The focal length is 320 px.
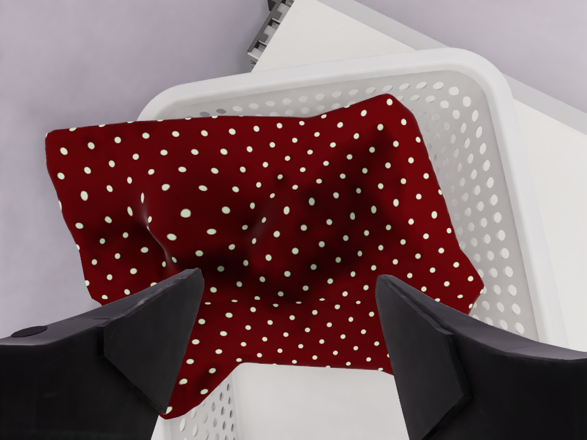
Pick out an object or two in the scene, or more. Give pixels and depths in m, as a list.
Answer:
- white plastic basket [503,119]: 0.218 m

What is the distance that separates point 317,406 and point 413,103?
281 mm

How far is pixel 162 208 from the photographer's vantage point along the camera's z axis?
0.600 feet

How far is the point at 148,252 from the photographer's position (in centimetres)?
21.5

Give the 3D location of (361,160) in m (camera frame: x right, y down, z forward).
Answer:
(0.045, -0.040, 0.213)

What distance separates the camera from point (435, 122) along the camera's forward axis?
274 mm

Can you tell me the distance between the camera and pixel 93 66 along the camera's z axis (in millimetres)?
229

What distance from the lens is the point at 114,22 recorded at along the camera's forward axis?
8.94 inches

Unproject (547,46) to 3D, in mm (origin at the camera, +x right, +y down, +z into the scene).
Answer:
(221, -151, 281)

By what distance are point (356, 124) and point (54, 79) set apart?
7.80 inches

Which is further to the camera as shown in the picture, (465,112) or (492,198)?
(492,198)

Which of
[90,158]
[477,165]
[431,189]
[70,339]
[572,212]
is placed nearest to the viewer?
[70,339]

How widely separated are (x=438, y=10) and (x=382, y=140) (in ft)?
0.627

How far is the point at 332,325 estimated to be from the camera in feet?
0.757

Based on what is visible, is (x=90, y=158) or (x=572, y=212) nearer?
(x=90, y=158)

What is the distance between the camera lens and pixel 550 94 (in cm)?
32.5

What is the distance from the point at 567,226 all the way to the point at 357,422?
271mm

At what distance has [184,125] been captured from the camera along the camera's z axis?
8.16 inches
